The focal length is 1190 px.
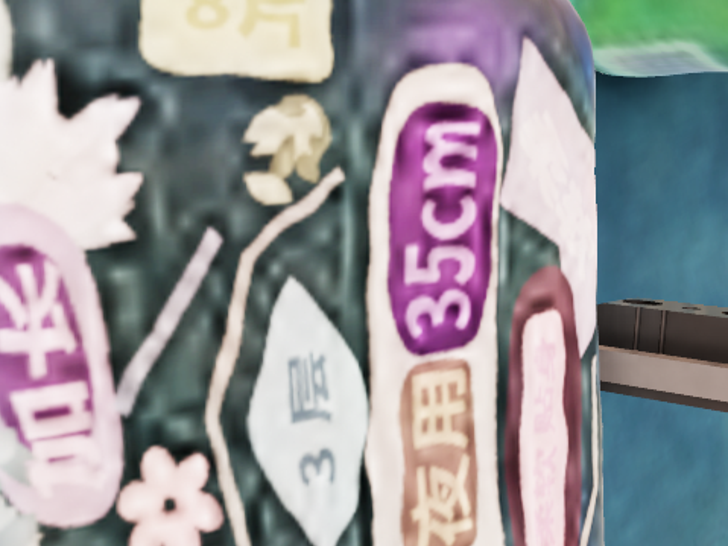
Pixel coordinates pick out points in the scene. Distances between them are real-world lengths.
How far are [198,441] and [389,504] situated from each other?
31 mm

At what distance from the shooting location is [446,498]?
16.4 cm

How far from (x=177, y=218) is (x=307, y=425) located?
32 mm

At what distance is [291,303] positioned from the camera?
0.481 feet

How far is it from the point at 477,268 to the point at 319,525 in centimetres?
4.1

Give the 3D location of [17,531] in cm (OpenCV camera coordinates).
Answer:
(-3.9, 2.9, 12.9)

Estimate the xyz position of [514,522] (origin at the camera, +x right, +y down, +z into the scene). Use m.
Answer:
(0.021, 0.036, 0.172)

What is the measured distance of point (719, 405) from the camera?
18.5 centimetres

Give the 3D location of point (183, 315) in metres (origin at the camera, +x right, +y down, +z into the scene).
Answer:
(-0.021, 0.005, 0.138)

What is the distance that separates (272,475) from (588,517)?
0.061m

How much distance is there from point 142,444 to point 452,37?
0.214 feet

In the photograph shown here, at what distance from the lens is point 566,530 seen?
0.181 metres

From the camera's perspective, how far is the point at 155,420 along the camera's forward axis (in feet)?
0.450

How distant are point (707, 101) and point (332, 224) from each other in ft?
1.004

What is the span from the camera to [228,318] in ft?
0.461

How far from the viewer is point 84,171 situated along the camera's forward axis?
130 millimetres

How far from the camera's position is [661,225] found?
417 millimetres

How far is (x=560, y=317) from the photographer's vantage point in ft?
0.582
